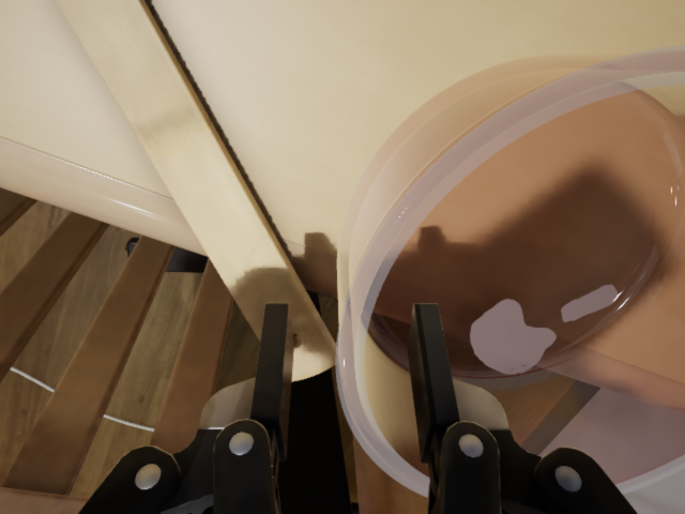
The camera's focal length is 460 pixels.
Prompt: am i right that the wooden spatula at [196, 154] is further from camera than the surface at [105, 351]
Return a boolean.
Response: False

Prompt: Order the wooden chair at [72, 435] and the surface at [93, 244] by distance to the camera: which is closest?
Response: Looks like the wooden chair at [72, 435].

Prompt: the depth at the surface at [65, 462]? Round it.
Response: Maybe 18 centimeters.

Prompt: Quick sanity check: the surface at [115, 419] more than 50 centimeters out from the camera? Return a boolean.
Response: True

